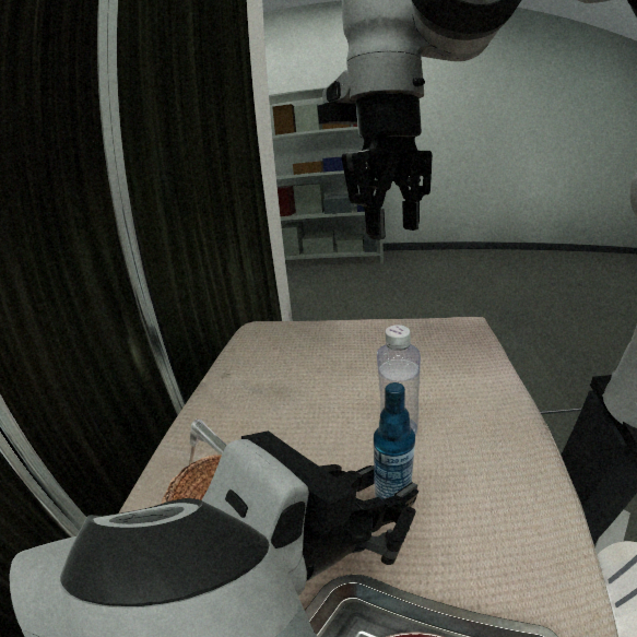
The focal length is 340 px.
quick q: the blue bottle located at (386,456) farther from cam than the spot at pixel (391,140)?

No.

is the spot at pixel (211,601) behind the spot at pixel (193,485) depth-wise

No.

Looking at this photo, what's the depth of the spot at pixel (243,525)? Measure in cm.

11.4 cm.

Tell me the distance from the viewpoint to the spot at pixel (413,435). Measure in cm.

30.0 cm.

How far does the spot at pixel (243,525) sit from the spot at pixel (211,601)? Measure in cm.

4.3 cm.

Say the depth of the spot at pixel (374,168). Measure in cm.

36.1 cm.

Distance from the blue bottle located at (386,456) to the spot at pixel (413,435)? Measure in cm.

3.2 cm.

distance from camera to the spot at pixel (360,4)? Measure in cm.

25.7 cm.

